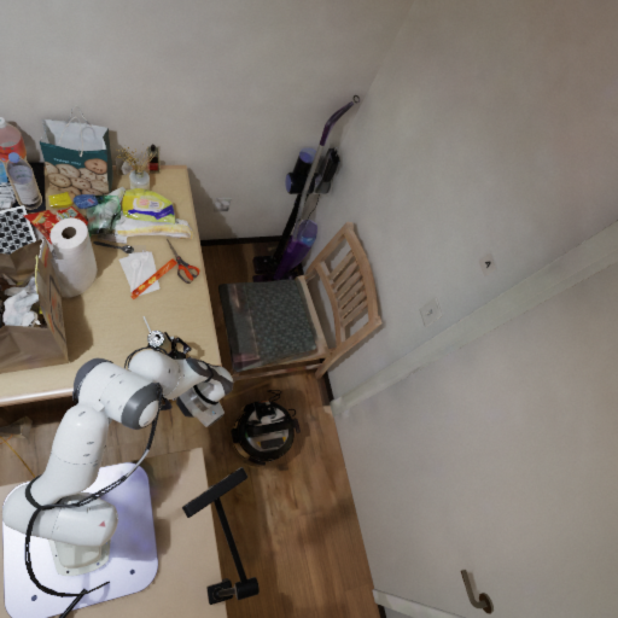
Please estimate how far the paper towel roll @ column 81, row 269 lies from the brown paper bag @ column 13, row 353. Use a full sentence.
The vector from the paper towel roll @ column 81, row 269 to the brown paper bag @ column 13, row 353 has a length of 33 cm.
From the camera, how far is the brown paper bag @ column 13, row 353? Use a full sentence.
The scene depth at the brown paper bag @ column 13, row 353 is 149 cm.
From the camera, how far is the spot at column 583, row 386? Use a full sentence.
From where the picture was taken, the spot at column 583, row 386 is about 117 cm away.
Along the viewing direction, how far away is the spot at column 584, row 483? Use a full sentence.
The range from the camera to the spot at column 584, row 483 is 120 cm.
Find which of the wooden chair @ column 319, row 353 and the paper towel roll @ column 81, row 269 lies farther from the camera. Use a full sentence.
Measured from the camera, the farther of the wooden chair @ column 319, row 353 and the paper towel roll @ column 81, row 269 is the wooden chair.
